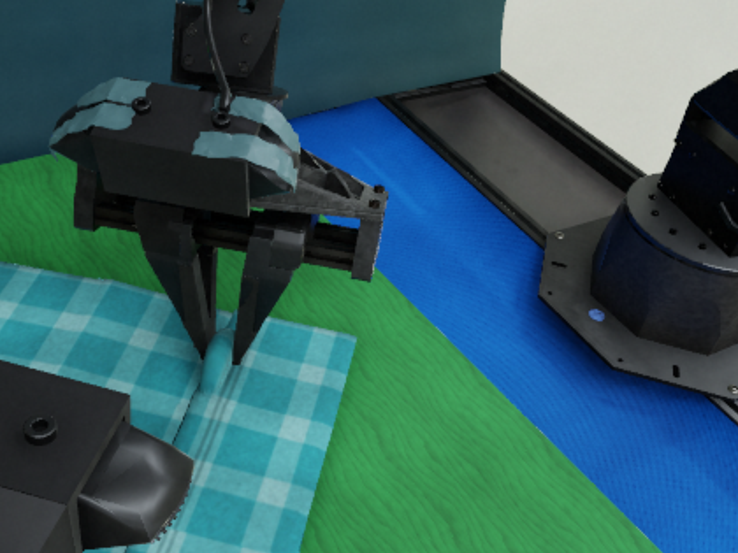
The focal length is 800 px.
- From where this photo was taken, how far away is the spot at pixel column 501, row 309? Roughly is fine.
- Looking through the camera, the spot at pixel column 501, row 309 is about 26 inches away.
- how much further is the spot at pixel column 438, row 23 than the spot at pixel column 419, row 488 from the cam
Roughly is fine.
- The spot at pixel column 438, row 23 is farther from the camera than the spot at pixel column 419, row 488 by 19 inches.
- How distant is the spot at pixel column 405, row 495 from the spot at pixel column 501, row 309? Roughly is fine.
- A straight line from the spot at pixel column 501, row 309 to the spot at pixel column 405, row 495 would be 11 inches long.
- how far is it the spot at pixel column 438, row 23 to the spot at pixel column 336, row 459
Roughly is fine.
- A string stretched from the spot at pixel column 438, row 23 to the spot at pixel column 336, row 459 would measure 24 inches.
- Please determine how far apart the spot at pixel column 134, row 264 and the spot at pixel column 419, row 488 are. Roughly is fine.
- The straight-line distance between the spot at pixel column 134, row 264 and the spot at pixel column 419, row 488 is 9 inches.
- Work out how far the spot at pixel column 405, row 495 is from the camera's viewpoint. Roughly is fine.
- From the lens, the spot at pixel column 405, row 495 is about 16 inches away.
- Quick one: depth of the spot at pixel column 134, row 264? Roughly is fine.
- The distance between the camera and the spot at pixel column 134, row 264 comes out to 20 inches.
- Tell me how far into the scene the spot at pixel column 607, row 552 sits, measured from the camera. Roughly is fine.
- The picture puts the spot at pixel column 607, row 552 at a depth of 15 inches.
